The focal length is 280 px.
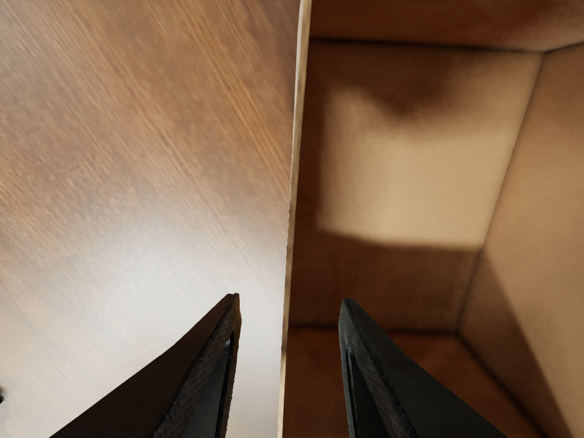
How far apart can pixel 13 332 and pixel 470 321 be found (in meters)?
0.333

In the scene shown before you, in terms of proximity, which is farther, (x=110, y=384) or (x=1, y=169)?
(x=110, y=384)

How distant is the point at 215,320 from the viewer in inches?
2.96

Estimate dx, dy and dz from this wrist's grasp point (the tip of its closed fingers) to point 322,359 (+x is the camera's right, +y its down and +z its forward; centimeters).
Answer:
(2.0, 5.6, 7.5)

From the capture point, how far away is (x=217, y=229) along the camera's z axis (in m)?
0.178

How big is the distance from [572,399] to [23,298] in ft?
1.075

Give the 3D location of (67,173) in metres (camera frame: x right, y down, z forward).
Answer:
(-0.136, -0.028, 0.165)

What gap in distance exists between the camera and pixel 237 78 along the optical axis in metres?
0.149

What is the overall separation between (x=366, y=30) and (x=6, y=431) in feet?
1.354

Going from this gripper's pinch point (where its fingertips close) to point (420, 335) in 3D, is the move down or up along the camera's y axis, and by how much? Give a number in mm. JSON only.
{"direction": "down", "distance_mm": 52}

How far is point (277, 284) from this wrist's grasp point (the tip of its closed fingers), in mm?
95

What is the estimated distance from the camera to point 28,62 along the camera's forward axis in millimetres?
145

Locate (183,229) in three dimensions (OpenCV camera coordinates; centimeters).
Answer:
(-7.0, 0.7, 17.8)

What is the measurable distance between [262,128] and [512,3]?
0.113 m

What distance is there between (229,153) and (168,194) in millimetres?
47

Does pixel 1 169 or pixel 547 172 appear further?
pixel 1 169

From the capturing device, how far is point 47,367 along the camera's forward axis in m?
0.216

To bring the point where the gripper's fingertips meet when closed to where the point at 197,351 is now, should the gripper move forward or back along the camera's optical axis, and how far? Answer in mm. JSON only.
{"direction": "back", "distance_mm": 38}

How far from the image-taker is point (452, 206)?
0.172 meters

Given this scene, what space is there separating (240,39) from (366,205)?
0.115 meters

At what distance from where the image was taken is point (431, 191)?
169mm

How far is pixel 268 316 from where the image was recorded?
0.202 m

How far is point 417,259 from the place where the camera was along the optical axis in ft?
0.605

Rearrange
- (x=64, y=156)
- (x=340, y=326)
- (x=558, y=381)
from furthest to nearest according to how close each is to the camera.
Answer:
(x=64, y=156) > (x=558, y=381) > (x=340, y=326)

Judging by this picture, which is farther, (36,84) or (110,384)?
(110,384)

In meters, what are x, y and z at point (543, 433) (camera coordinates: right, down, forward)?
(0.127, 0.108, 0.140)

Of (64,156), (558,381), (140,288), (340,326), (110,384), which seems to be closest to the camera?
(340,326)
